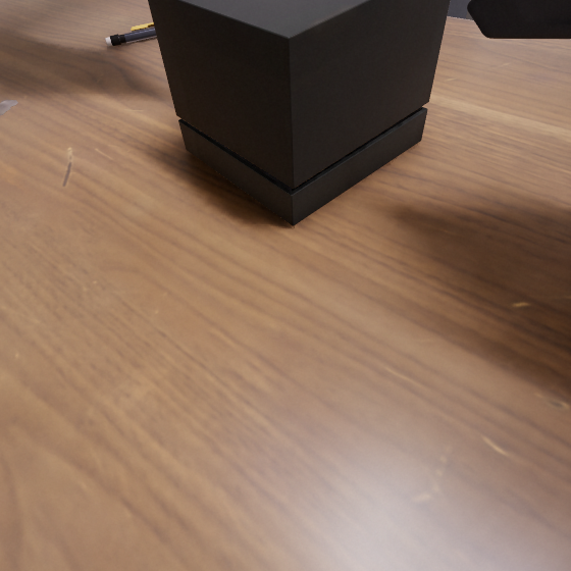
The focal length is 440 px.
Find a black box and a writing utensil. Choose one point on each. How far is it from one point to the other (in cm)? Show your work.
Black box: at (328, 9), depth ≈ 14.3 cm
Writing utensil: at (137, 31), depth ≈ 34.9 cm
Offset in the image plane ≈ 15.2 cm
Depth offset = 34.9 - 14.3 = 20.6 cm
Total distance = sqrt(offset in the image plane^2 + depth offset^2) = sqrt(15.2^2 + 20.6^2) = 25.6 cm
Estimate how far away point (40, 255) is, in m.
0.20
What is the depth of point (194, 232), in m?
0.20
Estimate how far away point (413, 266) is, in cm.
16.8
